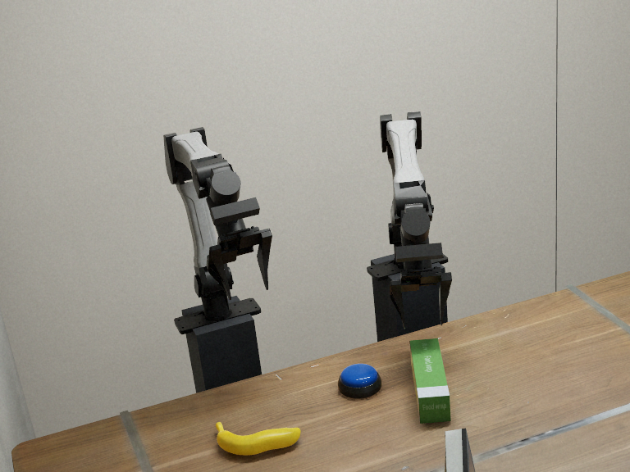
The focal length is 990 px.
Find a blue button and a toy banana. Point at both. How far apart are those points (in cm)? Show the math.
Blue button: at (353, 383), depth ~ 196.8 cm
Toy banana: at (273, 437), depth ~ 182.6 cm
Difference in the image plane ~ 17.1 cm
Depth difference = 196.8 - 182.6 = 14.2 cm
Total distance = sqrt(difference in the image plane**2 + depth difference**2) = sqrt(17.1**2 + 14.2**2) = 22.2 cm
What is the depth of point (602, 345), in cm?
206.2
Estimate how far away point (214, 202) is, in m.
1.94
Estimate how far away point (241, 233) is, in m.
1.92
